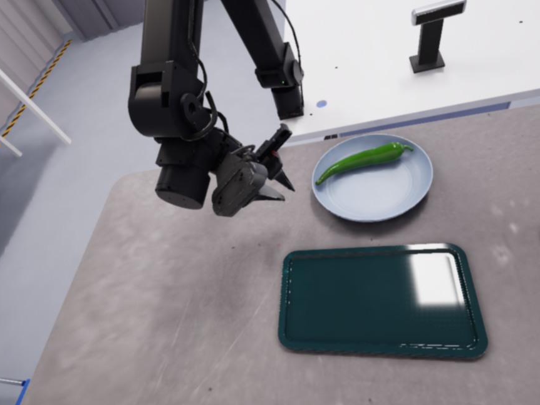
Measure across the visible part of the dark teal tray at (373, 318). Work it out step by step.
Physical size: about 16.5 cm
Edge pixels: (382, 354), (387, 246)
Size in pixels = sqrt((387 - 382)^2 + (354 - 246)^2) = 108 px
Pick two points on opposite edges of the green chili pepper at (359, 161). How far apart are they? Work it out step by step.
Physical size: about 15.5 cm
Edge pixels: (321, 174), (408, 145)
Size in pixels = sqrt((408 - 321)^2 + (174 - 145)^2) = 92 px
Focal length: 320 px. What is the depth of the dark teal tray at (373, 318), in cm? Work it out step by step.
Distance from the camera = focal length * physical size / size in pixels = 320 * 16.5 / 108 = 48.9 cm
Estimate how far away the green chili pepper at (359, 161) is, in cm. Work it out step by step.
Distance from the camera = focal length * physical size / size in pixels = 320 * 15.5 / 92 = 53.9 cm
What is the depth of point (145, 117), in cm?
35.5
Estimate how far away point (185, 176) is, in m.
0.39
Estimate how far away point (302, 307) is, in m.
0.49
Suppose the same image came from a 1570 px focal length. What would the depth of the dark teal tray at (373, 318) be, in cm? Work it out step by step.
Distance from the camera = focal length * physical size / size in pixels = 1570 * 16.5 / 108 = 239.9 cm
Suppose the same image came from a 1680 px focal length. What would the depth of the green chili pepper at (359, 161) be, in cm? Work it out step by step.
Distance from the camera = focal length * physical size / size in pixels = 1680 * 15.5 / 92 = 283.0 cm
